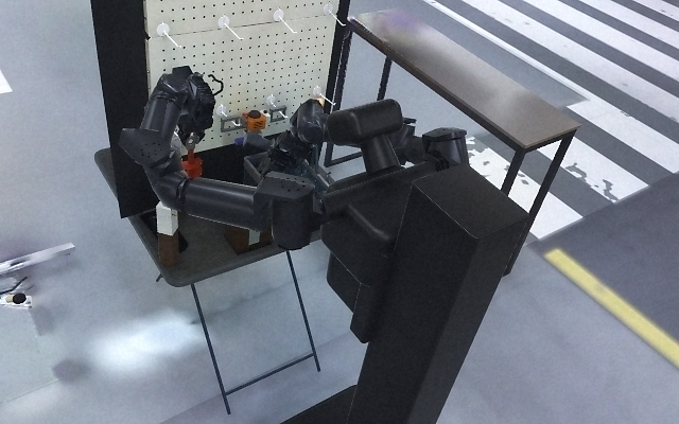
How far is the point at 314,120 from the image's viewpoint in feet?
5.56

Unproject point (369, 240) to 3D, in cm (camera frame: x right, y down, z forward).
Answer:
(6.2, 5.8, 126.3)

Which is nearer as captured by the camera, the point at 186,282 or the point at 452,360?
the point at 452,360

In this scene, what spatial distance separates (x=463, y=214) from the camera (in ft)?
3.62

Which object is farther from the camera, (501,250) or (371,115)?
(371,115)

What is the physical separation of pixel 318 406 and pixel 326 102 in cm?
108.4

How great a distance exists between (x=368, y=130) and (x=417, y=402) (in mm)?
622

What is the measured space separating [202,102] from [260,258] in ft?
2.14

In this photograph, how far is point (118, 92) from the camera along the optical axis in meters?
1.74

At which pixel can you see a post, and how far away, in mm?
(167, 225), 1785 mm

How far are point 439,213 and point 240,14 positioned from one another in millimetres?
938

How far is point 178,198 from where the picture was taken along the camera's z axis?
1.27 m

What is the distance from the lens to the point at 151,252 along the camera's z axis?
1.94 m

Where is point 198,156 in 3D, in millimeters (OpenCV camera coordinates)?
(-471, -187, 2065)

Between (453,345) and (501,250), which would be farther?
(453,345)

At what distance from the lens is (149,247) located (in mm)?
1952

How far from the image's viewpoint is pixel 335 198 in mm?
1301

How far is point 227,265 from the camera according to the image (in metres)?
1.94
